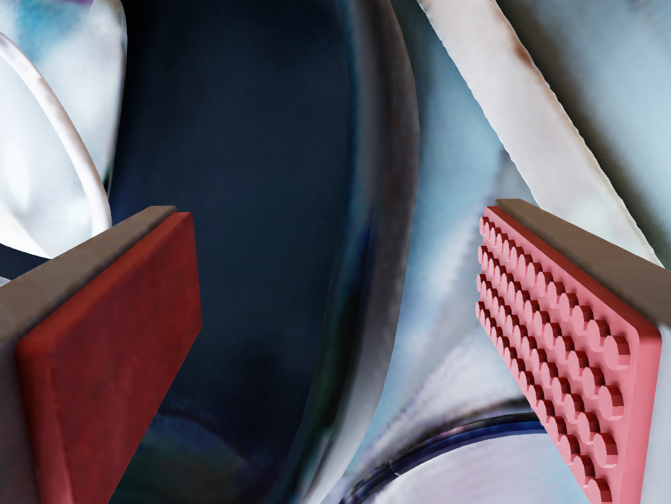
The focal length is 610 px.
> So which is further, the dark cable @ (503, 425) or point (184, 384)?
Point (184, 384), it's more distant.
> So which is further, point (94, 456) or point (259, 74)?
Point (259, 74), it's more distant.
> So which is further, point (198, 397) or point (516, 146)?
Point (198, 397), it's more distant.
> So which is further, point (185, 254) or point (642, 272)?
Point (185, 254), it's more distant.
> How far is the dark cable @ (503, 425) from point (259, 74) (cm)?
Looks like 10.3 centimetres.
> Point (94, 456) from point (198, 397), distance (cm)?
I get 11.0 centimetres.
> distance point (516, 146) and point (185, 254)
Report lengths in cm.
I get 7.9 centimetres.
